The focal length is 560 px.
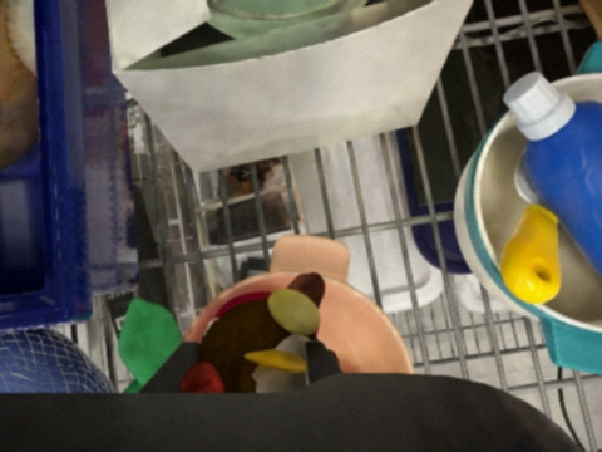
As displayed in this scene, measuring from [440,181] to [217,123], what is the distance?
1.573ft

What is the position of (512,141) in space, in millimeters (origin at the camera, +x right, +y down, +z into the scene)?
(123, -49, 330)

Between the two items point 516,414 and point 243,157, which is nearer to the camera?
point 516,414

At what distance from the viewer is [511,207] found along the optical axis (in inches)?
12.75

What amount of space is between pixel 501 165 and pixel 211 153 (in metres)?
0.17

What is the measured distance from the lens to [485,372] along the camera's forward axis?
1.02 meters

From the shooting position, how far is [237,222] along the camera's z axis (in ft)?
2.21

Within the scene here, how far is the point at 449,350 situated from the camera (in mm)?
1030

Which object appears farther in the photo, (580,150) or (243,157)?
(243,157)

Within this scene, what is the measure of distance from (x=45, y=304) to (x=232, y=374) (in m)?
0.11

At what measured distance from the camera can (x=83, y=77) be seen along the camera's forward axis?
0.865ft

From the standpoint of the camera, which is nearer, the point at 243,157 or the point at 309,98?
the point at 309,98

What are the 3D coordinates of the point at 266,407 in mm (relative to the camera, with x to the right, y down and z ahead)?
(-1, 7, 22)

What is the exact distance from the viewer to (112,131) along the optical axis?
302 millimetres

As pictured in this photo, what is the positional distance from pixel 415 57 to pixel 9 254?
0.843 ft

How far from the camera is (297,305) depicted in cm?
13.1

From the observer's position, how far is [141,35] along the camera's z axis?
0.20 m
